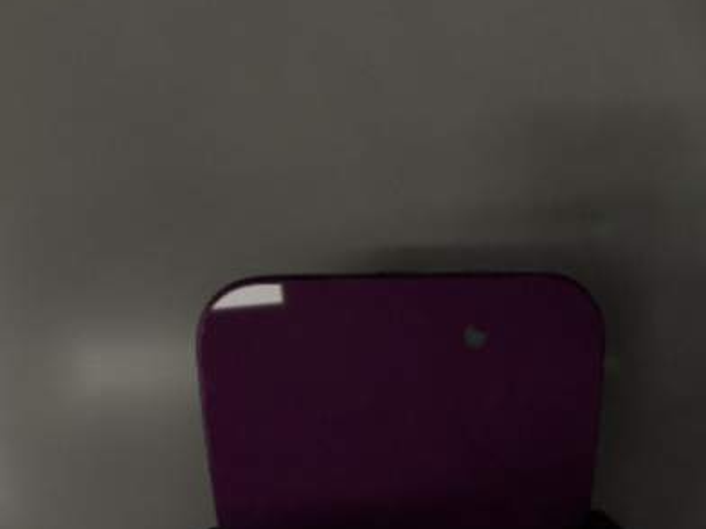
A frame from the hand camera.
The scene depth at the phone @ (x=479, y=423) is 80 millimetres.
In this photo, of the spot at pixel (x=508, y=193) and the spot at pixel (x=575, y=461), the more distant one is the spot at pixel (x=508, y=193).
In this image, the depth of the spot at pixel (x=665, y=346) is roughly 118 millimetres.
The spot at pixel (x=681, y=344) lies at roughly 117 millimetres from the camera.
The range from the camera to the spot at pixel (x=557, y=152) is 123 millimetres.
Straight-line distance, the phone @ (x=479, y=423) to the spot at pixel (x=690, y=101): 115 millimetres.
